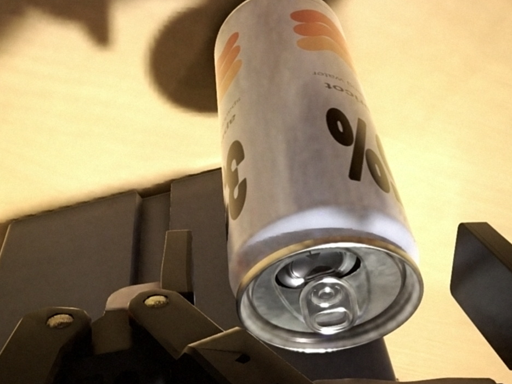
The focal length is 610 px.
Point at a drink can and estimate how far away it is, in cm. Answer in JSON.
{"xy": [302, 262], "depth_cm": 17.9}
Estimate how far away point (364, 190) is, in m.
0.17
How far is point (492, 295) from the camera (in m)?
0.14
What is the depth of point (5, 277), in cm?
33.0
